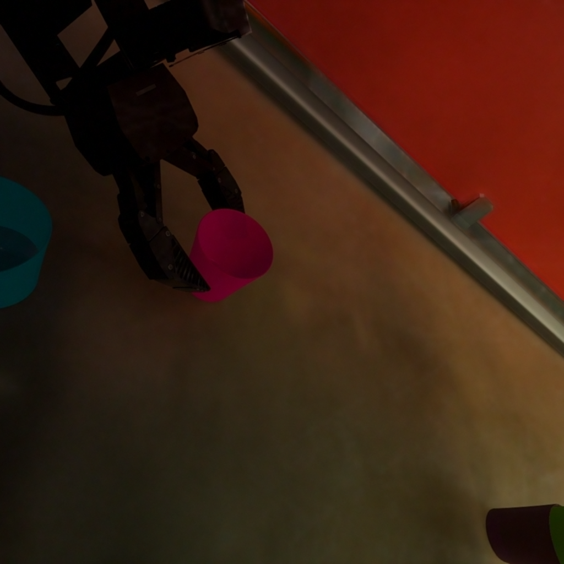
### How distant is the pink plastic cup at (223, 265) from the spot at (46, 12) (cm)? Digits only.
25.4

### How distant is the purple plastic cup at (511, 536) from the spot at (141, 21) (cm)? Digits only.
63.7

### How distant is the spot at (164, 9) from the spot at (102, 135) (cm)? Digits only.
9.0

